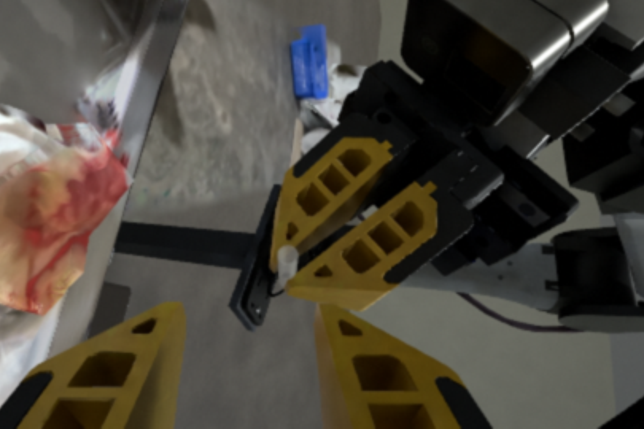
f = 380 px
Looking down the gripper's axis, the fingertips are behind the spot at (616, 180) by 4 inches.
The approach depth from the fingertips to the spot at (453, 121) is about 3 inches.
The arm's lateral step to align the jaws with the spot at (453, 121) is 3 inches right.
